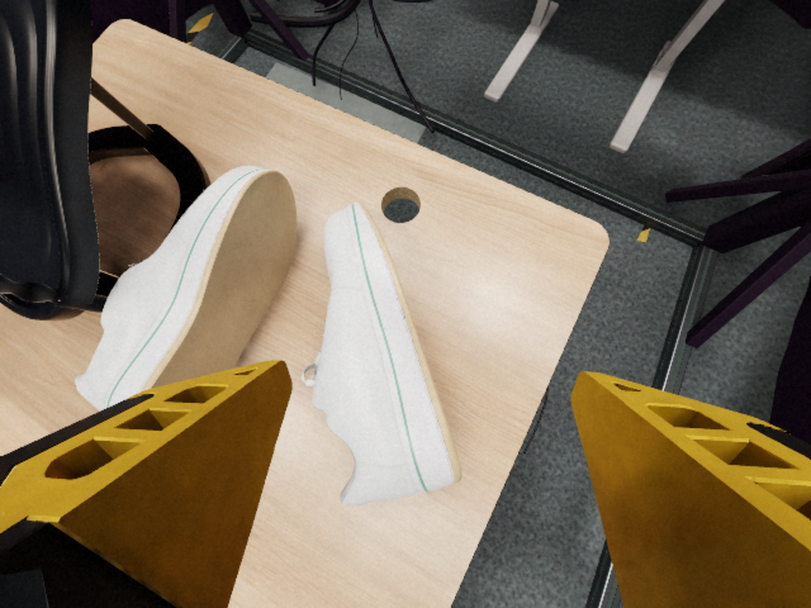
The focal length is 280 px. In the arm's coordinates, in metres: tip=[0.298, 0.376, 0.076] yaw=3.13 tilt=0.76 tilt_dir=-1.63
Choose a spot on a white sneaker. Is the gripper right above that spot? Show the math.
White sneaker: pixel (395, 445)
Going straight down, the gripper lands at: (421, 366)
Error right in the image: about -0.018 m
Error up in the image: about -0.059 m
Image right, in the arm's axes = (cos(yaw), sin(yaw)) = (cos(3.13), sin(3.13)) = (-1.000, 0.012)
Image up, in the arm's axes = (-sin(yaw), cos(yaw)) = (-0.012, -1.000)
Move = error right * image right + error up * image up = -0.018 * (-1.000, 0.012) + (-0.059) * (-0.012, -1.000) = (0.019, 0.059) m
Target = tip + move = (0.298, 0.376) + (0.019, 0.059) = (0.317, 0.435) m
Length of the move = sqrt(0.019^2 + 0.059^2) = 0.062 m
Lined up (within 0.02 m)? 0.062 >= 0.02, so no
